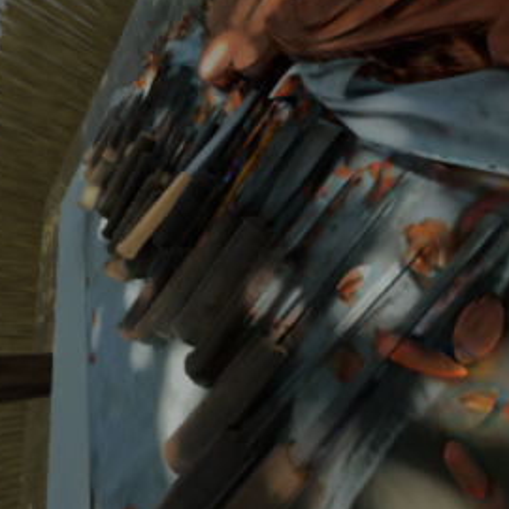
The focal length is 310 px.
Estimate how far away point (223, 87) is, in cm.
34.6
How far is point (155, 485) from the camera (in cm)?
30.4
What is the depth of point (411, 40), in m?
0.17
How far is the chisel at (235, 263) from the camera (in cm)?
24.7
